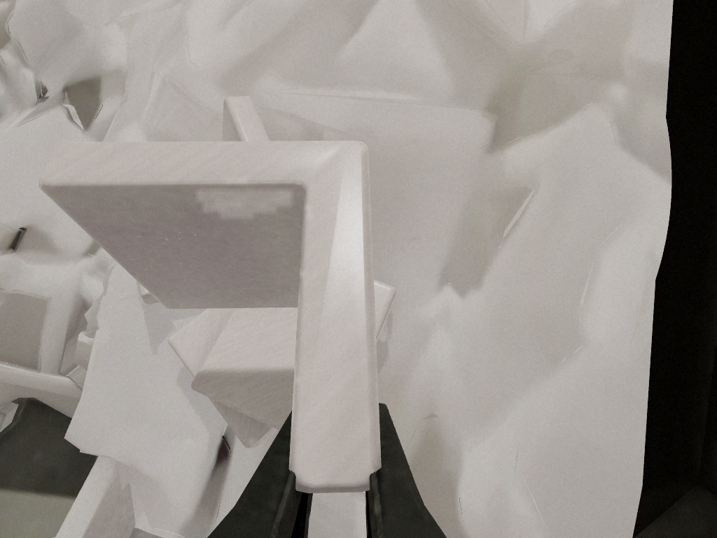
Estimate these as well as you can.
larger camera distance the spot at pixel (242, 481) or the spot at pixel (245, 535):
The spot at pixel (242, 481)
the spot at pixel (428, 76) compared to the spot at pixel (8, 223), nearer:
The spot at pixel (428, 76)
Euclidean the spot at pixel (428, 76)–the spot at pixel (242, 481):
30 cm
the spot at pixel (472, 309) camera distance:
26 cm
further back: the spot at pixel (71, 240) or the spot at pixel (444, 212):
The spot at pixel (71, 240)
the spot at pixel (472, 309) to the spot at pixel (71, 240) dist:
45 cm
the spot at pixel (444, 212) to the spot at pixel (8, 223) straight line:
50 cm
